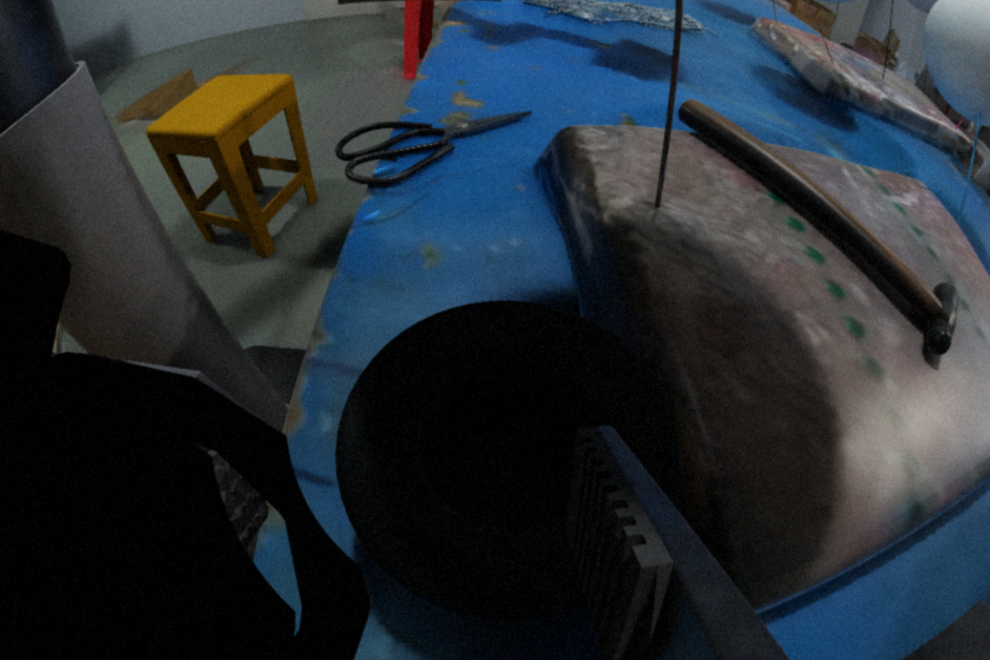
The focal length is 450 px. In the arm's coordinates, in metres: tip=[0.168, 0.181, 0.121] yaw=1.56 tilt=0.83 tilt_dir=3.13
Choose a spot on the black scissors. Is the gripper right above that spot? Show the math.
Black scissors: pixel (460, 129)
Going straight down, the gripper lands at: (433, 526)
Gap right in the image ≈ -0.003 m
Gap up in the image ≈ 0.342 m
Image right, in the arm's axes = (cos(yaw), sin(yaw)) = (cos(1.56), sin(1.56)) = (0.011, 1.000)
Image up, in the arm's axes = (-sin(yaw), cos(yaw)) = (-1.000, 0.011)
Move = gap right × image right + gap up × image up = -0.003 × (0.011, 1.000) + 0.342 × (-1.000, 0.011) = (-0.342, 0.001) m
Goal = tip + move = (0.168, 0.181) + (-0.342, 0.001) = (-0.174, 0.182) m
Length of the move = √((-0.342)² + 0.001²) = 0.342 m
Lined up (within 0.02 m)? 0.342 ≥ 0.02, so no
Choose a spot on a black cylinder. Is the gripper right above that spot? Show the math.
Black cylinder: pixel (390, 447)
Going straight down, the gripper lands at: (433, 526)
Gap right in the image ≈ -0.015 m
Gap up in the image ≈ 0.026 m
Image right, in the arm's axes = (cos(yaw), sin(yaw)) = (cos(1.56), sin(1.56)) = (0.011, 1.000)
Image up, in the arm's axes = (-sin(yaw), cos(yaw)) = (-1.000, 0.011)
Move = gap right × image right + gap up × image up = -0.015 × (0.011, 1.000) + 0.026 × (-1.000, 0.011) = (-0.026, -0.015) m
Goal = tip + move = (0.168, 0.181) + (-0.026, -0.015) = (0.142, 0.166) m
Length of the move = √((-0.026)² + (-0.015)²) = 0.030 m
Lined up (within 0.02 m)? 0.030 ≥ 0.02, so no
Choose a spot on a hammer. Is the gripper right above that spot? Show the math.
Hammer: pixel (816, 205)
Going straight down, the gripper lands at: (433, 526)
Gap right in the image ≈ 0.254 m
Gap up in the image ≈ 0.188 m
Image right, in the arm's axes = (cos(yaw), sin(yaw)) = (cos(1.56), sin(1.56)) = (0.011, 1.000)
Image up, in the arm's axes = (-sin(yaw), cos(yaw)) = (-1.000, 0.011)
Move = gap right × image right + gap up × image up = 0.254 × (0.011, 1.000) + 0.188 × (-1.000, 0.011) = (-0.185, 0.256) m
Goal = tip + move = (0.168, 0.181) + (-0.185, 0.256) = (-0.017, 0.437) m
Length of the move = √((-0.185)² + 0.256²) = 0.316 m
Lined up (within 0.02 m)? 0.316 ≥ 0.02, so no
